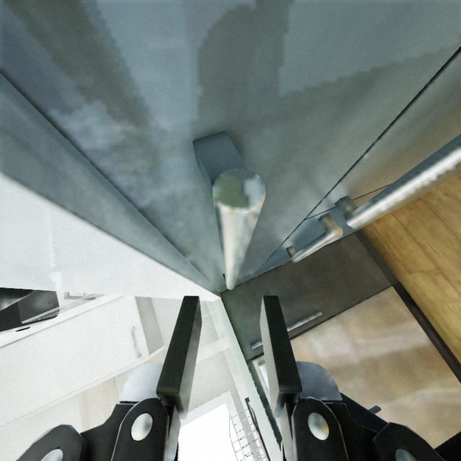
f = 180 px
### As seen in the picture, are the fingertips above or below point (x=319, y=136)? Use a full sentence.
The fingertips appear below point (x=319, y=136) in the picture.

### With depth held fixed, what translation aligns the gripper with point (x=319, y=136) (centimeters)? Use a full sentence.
In the plane at right angles to the fingers, the tool must move to align with point (x=319, y=136) by 4.3 cm to the right and 7.7 cm up.

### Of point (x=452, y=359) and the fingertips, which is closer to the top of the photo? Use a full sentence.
The fingertips are nearer the top of the photo than point (x=452, y=359).

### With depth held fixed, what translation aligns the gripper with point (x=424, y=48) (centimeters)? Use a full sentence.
In the plane at right angles to the fingers, the tool must move to align with point (x=424, y=48) by 7.2 cm to the right and 10.6 cm up.

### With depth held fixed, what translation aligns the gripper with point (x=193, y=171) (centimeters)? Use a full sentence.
In the plane at right angles to the fingers, the tool must move to align with point (x=193, y=171) by 1.6 cm to the left and 6.4 cm up.

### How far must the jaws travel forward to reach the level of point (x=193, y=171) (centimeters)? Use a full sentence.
To be level with point (x=193, y=171), the gripper must still advance 1.7 cm.

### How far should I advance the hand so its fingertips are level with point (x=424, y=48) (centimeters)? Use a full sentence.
Only counting the approach direction, point (x=424, y=48) is forward of the fingertip plane by 3.0 cm.

